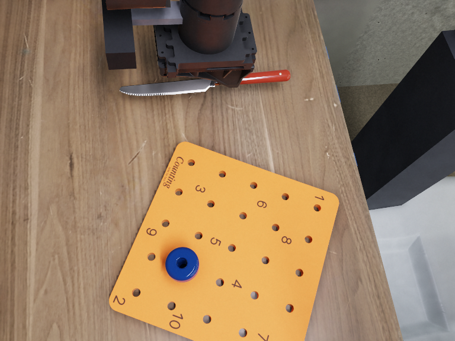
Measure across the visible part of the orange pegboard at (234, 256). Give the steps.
True size ≈ 20.5 cm
Edges: (142, 224), (317, 286)
Apparent size = √((317 − 142)² + (286 − 224)²) = 186 px
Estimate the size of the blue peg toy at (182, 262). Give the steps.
True size ≈ 3.4 cm
Edges: (182, 247), (182, 282)
Apparent size = 282 − 247 = 35 px
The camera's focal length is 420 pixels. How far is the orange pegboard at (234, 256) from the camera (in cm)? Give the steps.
Distance = focal length × true size ÷ apparent size = 420 × 20.5 ÷ 186 = 46.3 cm
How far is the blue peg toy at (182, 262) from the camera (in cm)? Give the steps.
Distance = focal length × true size ÷ apparent size = 420 × 3.4 ÷ 35 = 40.8 cm
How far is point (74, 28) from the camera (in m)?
0.570
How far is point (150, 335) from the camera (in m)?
0.431
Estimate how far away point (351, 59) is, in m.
1.450
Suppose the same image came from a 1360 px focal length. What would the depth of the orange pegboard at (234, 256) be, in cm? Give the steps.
Distance = focal length × true size ÷ apparent size = 1360 × 20.5 ÷ 186 = 149.9 cm
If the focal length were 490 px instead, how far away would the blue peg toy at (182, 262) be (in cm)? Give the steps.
Distance = focal length × true size ÷ apparent size = 490 × 3.4 ÷ 35 = 47.6 cm
